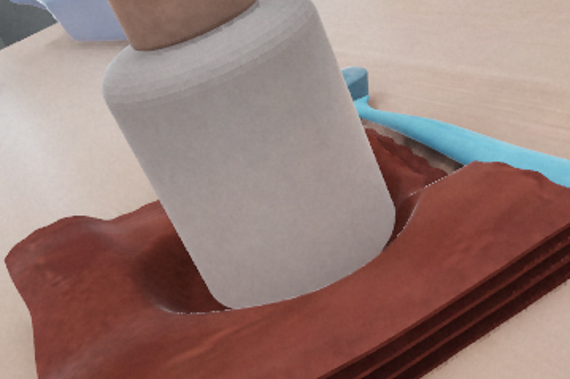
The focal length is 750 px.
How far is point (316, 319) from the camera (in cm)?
17.4
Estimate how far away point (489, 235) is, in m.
0.185
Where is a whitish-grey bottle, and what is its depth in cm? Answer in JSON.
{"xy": [231, 149], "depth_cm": 18.4}
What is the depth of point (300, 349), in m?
0.166
